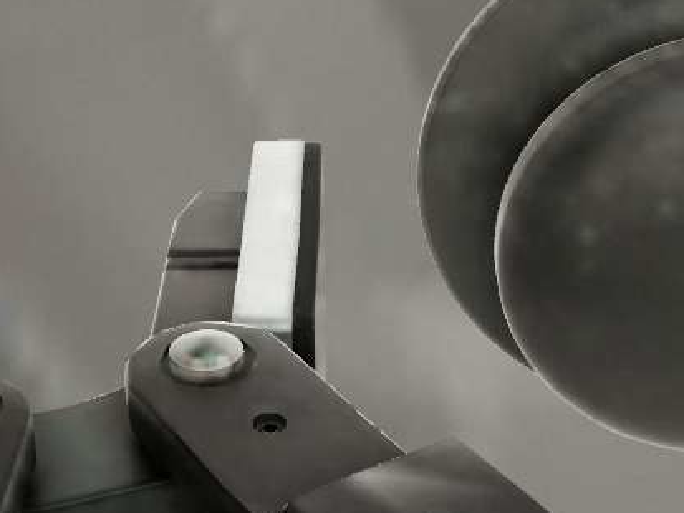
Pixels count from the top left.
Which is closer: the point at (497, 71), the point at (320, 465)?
the point at (320, 465)

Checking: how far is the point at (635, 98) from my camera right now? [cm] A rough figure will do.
About 15 cm from the camera.

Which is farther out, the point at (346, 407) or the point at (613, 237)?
The point at (613, 237) is more distant.

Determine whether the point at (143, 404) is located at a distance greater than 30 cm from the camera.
no

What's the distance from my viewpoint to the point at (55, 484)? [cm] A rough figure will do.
I'd estimate 11 cm.

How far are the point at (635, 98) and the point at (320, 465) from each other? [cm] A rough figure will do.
Just about 6 cm.

